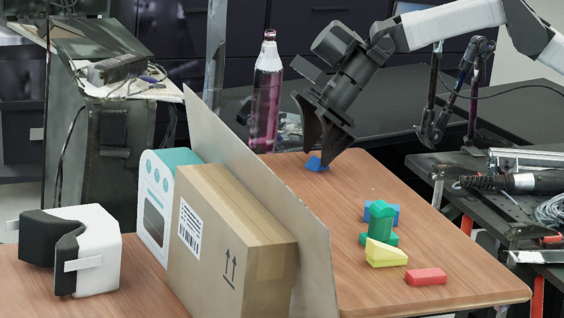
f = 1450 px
Let me check the distance from the white viewer @ x=75, y=247 to the blue triangular block @ x=314, y=163. [feet]
Answer: Approximately 1.7 feet.
For this image, is the carton @ x=252, y=276 less than 9 feet away from the camera?
Answer: yes
I want to know how far the spot at pixel x=415, y=276 is from the spot at pixel x=486, y=17. [feet]
Answer: Approximately 1.8 feet.
Along the viewing direction, how far away is the blue triangular block @ x=314, y=163 in feet?
Answer: Around 8.7 feet.
Camera-wise, the coiled grey cable @ x=557, y=203 or the spot at pixel x=307, y=21, which is closer?
Answer: Should be the coiled grey cable @ x=557, y=203.
Measure the straight-line distance from the coiled grey cable @ x=557, y=203 to the carton @ x=252, y=276. [feet]
Answer: Close to 2.3 feet.
